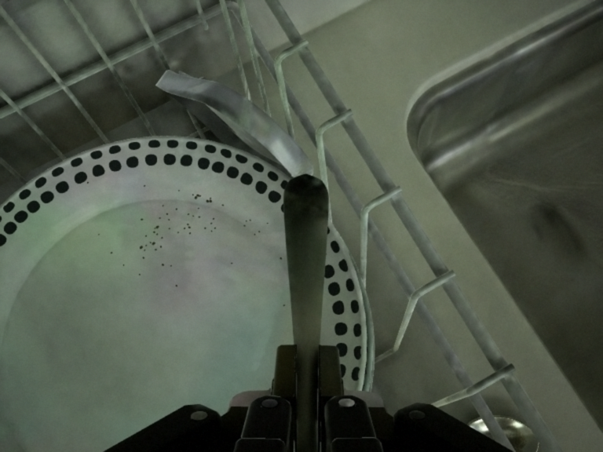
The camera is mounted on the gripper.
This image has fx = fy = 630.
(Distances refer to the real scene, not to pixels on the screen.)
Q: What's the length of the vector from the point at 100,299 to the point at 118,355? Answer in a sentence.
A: The direct distance between the point at 100,299 and the point at 118,355 works out to 3.9 centimetres.
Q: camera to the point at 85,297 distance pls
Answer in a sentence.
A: The estimated depth of the point at 85,297 from the camera is 40.0 centimetres.
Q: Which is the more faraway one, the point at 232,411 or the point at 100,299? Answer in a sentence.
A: As for the point at 232,411 and the point at 100,299, the farther away is the point at 100,299.
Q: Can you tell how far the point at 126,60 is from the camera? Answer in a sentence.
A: Looking through the camera, the point at 126,60 is about 46.2 centimetres away.
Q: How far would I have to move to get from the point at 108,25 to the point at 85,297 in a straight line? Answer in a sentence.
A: The 3D distance between the point at 108,25 and the point at 85,297 comes to 18.2 centimetres.
